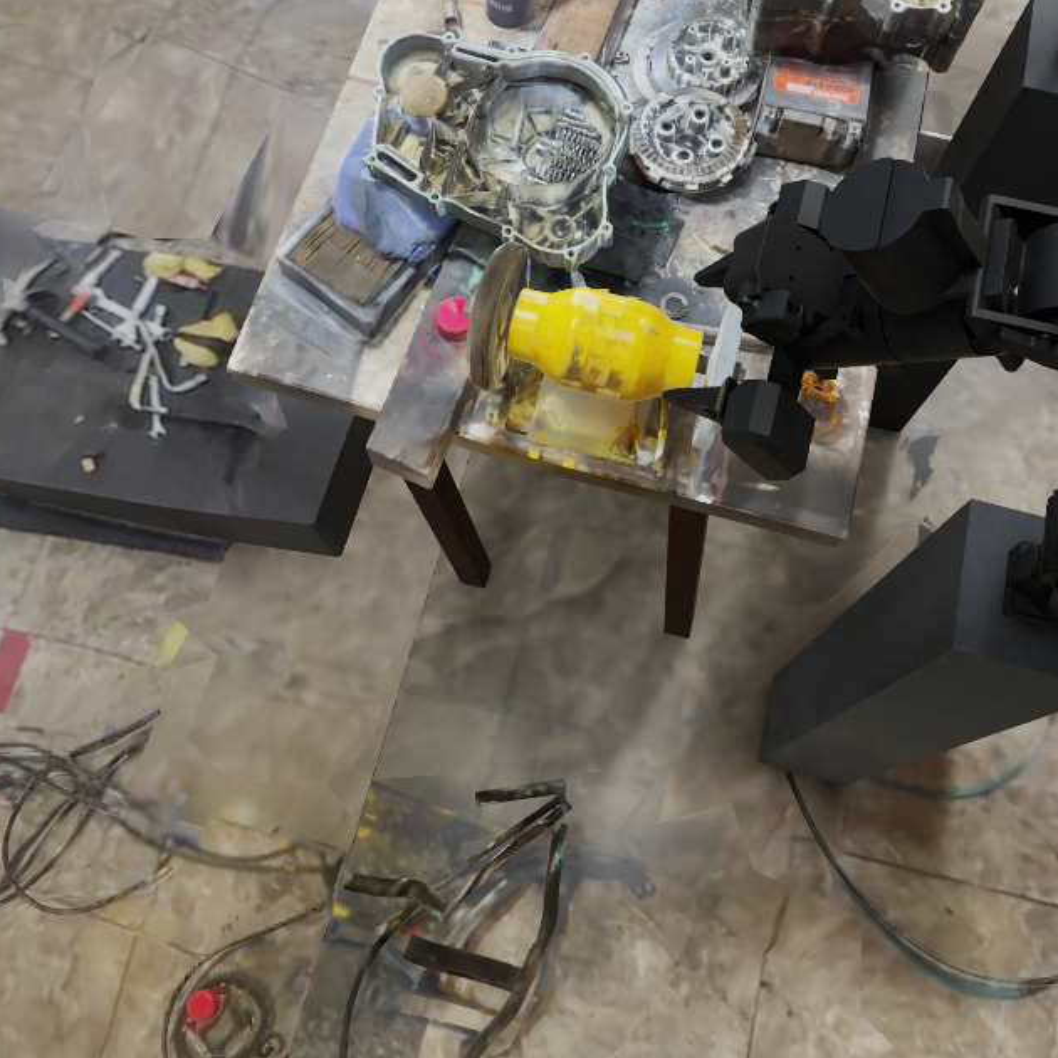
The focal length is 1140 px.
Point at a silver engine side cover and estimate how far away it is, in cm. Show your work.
Pixel: (474, 121)
Edge pixels: (372, 131), (617, 168)
Size in the image = √((617 - 372)² + (168 - 131)²) = 248 px
True size ≈ 23.2 cm
Depth = focal length × true size / size in the image = 1140 × 23.2 / 248 = 106.6 cm
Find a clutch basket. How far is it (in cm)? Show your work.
Pixel: (691, 155)
Edge pixels: (631, 130), (747, 150)
Size in the image = √((747 - 631)² + (150 - 130)²) = 118 px
True size ≈ 11.6 cm
Depth = focal length × true size / size in the image = 1140 × 11.6 / 118 = 112.1 cm
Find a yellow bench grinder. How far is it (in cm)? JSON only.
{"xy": [598, 398], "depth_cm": 97.4}
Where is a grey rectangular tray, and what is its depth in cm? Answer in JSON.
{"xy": [313, 262], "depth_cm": 105.3}
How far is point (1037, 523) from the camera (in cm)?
101.8
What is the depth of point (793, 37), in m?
1.100
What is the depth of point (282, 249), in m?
1.058
